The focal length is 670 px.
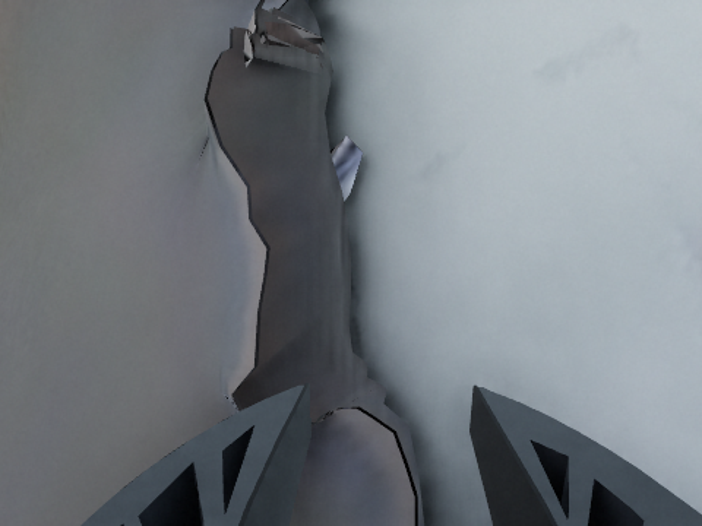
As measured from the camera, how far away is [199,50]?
159mm

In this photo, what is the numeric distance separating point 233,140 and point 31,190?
0.241 feet

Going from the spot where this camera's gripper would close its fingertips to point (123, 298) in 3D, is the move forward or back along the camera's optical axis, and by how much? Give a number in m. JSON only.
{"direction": "forward", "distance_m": 0.026}

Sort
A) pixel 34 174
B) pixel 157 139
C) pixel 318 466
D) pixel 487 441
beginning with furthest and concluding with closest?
pixel 34 174, pixel 157 139, pixel 318 466, pixel 487 441

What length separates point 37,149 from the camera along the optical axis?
17.8 centimetres

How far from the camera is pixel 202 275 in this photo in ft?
0.44

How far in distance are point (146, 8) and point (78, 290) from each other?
0.07 metres

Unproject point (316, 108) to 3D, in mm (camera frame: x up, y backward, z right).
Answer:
(37, -163, -8)

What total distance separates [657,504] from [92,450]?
111mm

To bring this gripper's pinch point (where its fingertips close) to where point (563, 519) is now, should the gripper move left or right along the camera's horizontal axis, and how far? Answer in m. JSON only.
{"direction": "right", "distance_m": 0.019}

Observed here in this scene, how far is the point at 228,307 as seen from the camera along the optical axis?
12.8cm

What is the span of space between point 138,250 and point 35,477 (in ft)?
0.18

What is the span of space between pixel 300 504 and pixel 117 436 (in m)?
0.04

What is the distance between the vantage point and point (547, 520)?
0.08m

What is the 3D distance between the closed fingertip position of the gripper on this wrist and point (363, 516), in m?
0.02

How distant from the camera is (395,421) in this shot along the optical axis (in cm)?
13.7

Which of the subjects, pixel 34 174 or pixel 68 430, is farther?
pixel 34 174

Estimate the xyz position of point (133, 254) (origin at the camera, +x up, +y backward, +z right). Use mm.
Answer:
(2, -150, -48)

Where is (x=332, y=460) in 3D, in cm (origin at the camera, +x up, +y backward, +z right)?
(-3.8, -13.0, -0.4)

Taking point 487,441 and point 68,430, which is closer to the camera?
point 487,441

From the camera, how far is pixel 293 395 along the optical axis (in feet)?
0.37

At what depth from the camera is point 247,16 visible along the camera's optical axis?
0.519 feet

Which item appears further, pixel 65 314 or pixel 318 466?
pixel 65 314

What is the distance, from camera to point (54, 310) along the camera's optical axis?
0.16m

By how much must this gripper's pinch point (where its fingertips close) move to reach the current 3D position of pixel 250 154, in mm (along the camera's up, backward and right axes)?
(53, -14, -27)

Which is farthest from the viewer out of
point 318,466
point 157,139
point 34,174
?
point 34,174

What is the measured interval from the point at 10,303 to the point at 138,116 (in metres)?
0.06
